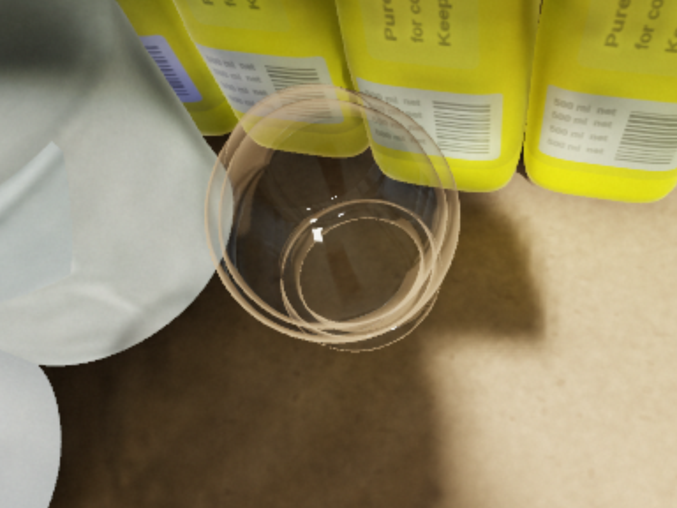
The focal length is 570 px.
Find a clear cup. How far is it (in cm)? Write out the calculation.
Position in the image: (341, 258)
Edges: (213, 168), (451, 263)
Apparent size = √((451 - 213)² + (263 - 168)²) = 256 px
Real size ≈ 6.8 cm
Distance from the camera = focal length × real size / apparent size = 570 × 6.8 / 256 = 15.1 cm
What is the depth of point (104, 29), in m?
0.150
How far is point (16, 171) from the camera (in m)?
0.131
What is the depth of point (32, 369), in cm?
19.8
